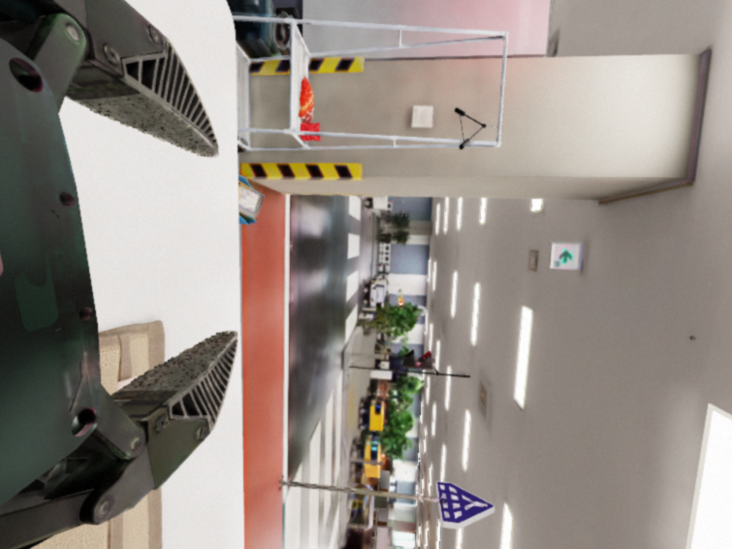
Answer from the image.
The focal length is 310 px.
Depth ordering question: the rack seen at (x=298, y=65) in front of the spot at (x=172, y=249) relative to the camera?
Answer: no
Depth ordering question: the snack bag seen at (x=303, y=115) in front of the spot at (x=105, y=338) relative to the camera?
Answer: no
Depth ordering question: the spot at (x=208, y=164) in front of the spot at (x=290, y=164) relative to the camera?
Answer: yes
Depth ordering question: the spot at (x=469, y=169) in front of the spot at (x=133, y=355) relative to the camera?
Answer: no
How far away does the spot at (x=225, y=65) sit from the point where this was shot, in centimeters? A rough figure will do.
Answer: 42cm
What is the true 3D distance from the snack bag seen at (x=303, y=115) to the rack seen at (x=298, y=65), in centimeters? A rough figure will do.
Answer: 25cm
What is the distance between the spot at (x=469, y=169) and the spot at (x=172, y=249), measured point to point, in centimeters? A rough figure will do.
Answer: 187cm
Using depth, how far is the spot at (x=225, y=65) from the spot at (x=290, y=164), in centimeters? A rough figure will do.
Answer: 165cm
